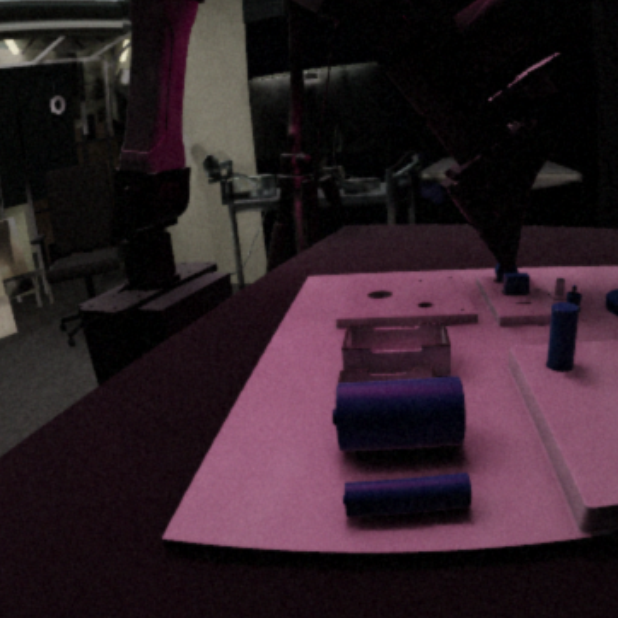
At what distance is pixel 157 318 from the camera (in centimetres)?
50.9

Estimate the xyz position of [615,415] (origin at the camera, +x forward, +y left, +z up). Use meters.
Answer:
(0.199, -0.145, -0.051)

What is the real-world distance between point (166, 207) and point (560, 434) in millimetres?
464

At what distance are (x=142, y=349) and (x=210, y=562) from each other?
1.287 ft

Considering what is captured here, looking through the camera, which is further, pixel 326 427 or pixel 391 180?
pixel 391 180

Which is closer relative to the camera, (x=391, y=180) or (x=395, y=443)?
(x=395, y=443)

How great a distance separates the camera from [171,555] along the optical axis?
0.180m

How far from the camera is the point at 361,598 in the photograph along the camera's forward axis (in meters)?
0.152

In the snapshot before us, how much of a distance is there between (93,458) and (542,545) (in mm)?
229

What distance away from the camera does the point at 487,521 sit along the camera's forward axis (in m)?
0.171

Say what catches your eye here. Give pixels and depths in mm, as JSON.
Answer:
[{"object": "large blue cylinder", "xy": [403, 417], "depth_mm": 210}, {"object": "thin blue cylinder", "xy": [441, 499], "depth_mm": 175}]

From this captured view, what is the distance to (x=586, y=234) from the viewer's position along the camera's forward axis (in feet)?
2.158

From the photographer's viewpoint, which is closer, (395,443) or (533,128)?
(395,443)

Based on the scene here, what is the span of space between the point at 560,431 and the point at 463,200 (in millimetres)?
237

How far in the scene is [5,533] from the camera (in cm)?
19.0

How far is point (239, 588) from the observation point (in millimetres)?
162

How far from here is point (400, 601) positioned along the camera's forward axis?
148 millimetres

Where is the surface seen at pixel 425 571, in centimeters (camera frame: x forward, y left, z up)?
(16.0, -4.1, -9.7)
